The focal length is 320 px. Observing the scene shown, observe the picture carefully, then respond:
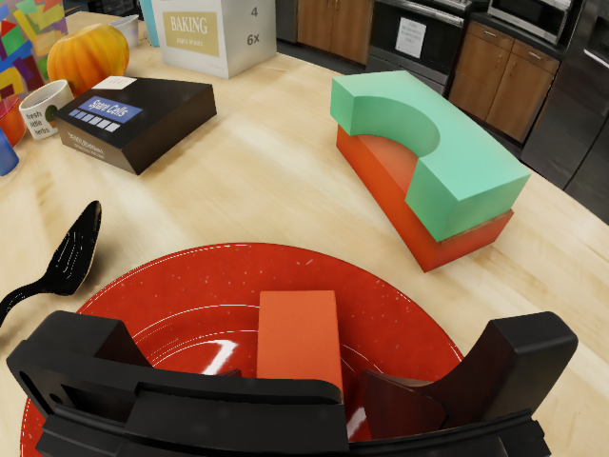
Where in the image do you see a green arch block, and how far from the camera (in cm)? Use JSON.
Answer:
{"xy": [476, 186], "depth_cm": 15.5}

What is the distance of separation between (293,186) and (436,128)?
12.2 cm

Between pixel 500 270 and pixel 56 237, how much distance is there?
0.369 meters

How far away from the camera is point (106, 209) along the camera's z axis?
0.241 m

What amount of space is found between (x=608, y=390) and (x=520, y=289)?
0.384 ft

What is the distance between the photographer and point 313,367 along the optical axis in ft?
0.416

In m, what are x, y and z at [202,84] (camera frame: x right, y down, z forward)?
(-0.109, -0.153, 0.301)

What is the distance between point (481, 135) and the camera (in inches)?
7.40

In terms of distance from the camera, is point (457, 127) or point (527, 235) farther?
point (527, 235)

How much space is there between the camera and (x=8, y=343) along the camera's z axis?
0.156 metres

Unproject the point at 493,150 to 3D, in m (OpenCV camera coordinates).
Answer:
(0.123, -0.051, 0.178)

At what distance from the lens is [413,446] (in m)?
0.036

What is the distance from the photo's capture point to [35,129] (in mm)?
307

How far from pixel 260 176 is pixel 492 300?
0.207m

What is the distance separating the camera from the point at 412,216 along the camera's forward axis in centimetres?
20.2

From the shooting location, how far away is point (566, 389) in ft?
0.470

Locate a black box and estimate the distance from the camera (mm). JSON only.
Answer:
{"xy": [135, 127], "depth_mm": 252}

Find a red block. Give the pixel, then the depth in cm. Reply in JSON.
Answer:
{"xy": [383, 155], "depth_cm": 22.7}

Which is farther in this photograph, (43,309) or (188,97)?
(188,97)

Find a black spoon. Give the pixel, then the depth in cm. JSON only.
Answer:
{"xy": [56, 279], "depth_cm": 18.9}

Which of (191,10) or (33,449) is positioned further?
(191,10)
